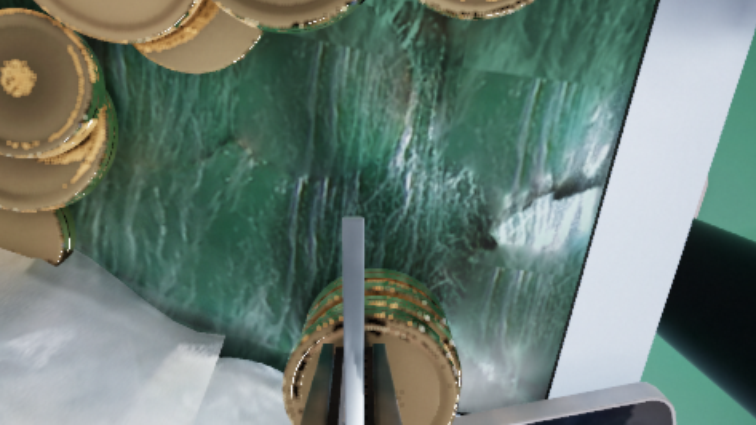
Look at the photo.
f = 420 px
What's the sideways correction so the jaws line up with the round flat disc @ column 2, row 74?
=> 14.5cm to the left
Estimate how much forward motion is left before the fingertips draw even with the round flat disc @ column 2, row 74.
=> around 5.1cm
